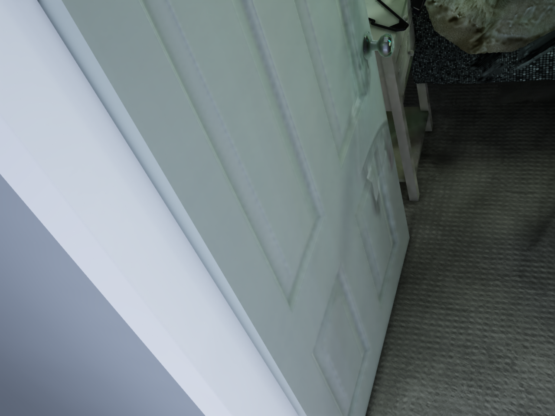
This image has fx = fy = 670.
Order the black clothes hanger near (397, 27) and the spot at (201, 217) by distance to the camera: which is closest?
The spot at (201, 217)
Compared to the spot at (306, 316), how much farther from the lens is the spot at (437, 208), in centimeters? Round it. Don't use digits.
Eighty-nine centimetres
The spot at (417, 139) — depth, in centimeters? Round it. Don't use digits.
Two hundred twenty-eight centimetres
Range to the spot at (543, 314), in centimeters? Round it. Don't use digits.
One hundred eighty-seven centimetres
Is it the case that the spot at (476, 211) lies farther from the camera than the spot at (434, 382)?
Yes
